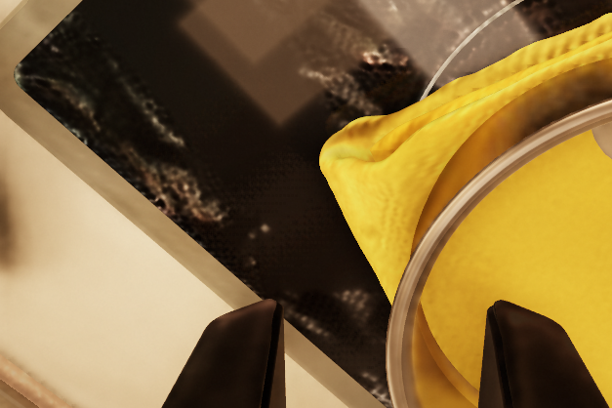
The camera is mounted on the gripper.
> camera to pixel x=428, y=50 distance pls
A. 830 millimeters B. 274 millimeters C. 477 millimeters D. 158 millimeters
D
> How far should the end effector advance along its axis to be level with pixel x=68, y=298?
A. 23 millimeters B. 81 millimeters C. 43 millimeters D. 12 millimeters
C
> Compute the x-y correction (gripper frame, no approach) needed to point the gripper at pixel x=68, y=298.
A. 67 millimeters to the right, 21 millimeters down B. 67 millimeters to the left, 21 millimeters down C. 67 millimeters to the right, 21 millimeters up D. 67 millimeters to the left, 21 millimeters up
B
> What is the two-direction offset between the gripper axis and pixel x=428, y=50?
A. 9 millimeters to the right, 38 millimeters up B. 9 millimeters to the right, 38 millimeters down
A
